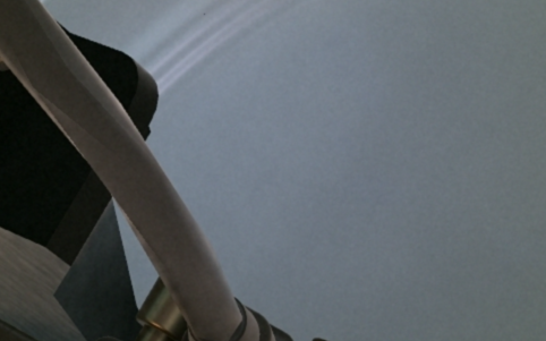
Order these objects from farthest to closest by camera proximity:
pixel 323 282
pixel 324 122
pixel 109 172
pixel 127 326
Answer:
pixel 324 122
pixel 323 282
pixel 127 326
pixel 109 172

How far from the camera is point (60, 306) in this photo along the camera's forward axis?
15.54 inches

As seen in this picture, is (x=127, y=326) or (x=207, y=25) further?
(x=207, y=25)

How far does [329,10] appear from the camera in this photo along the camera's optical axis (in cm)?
54.2

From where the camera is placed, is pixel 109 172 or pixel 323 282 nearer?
pixel 109 172

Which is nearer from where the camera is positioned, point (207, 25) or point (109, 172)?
point (109, 172)

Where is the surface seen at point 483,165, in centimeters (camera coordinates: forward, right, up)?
(49.4, 3.7, 0.1)

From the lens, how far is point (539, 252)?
0.473m

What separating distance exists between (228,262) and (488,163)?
5.0cm

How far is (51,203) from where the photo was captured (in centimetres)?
37.0

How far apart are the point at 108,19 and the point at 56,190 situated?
0.556 feet

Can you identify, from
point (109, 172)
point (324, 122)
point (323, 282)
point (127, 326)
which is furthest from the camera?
point (324, 122)

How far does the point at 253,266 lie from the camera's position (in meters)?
0.497

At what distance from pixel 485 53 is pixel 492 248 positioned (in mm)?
52

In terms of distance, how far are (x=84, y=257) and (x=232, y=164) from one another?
0.418ft

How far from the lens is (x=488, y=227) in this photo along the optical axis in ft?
1.581

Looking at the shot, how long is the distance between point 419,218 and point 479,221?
0.039ft

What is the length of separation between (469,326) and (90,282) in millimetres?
90

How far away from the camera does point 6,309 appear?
0.419m

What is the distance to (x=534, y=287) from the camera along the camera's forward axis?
1.532ft

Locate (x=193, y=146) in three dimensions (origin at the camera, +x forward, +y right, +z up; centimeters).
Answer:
(52.8, -1.5, 0.5)

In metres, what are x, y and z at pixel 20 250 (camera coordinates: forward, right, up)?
(0.381, -0.035, -0.011)

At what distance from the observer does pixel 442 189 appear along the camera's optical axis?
0.493m
